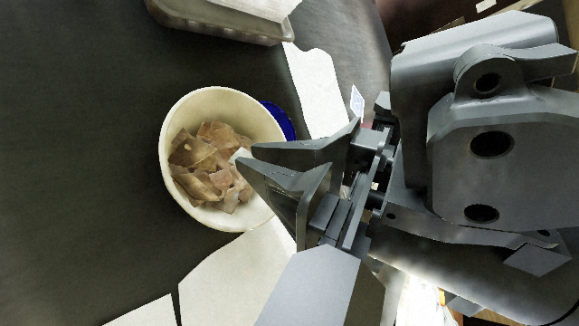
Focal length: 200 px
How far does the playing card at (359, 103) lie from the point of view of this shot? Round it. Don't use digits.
fifty-three centimetres
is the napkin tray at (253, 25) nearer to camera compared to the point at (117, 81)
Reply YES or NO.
NO
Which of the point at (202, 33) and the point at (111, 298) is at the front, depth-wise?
the point at (111, 298)
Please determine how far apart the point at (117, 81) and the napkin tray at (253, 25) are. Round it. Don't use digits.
seventeen centimetres
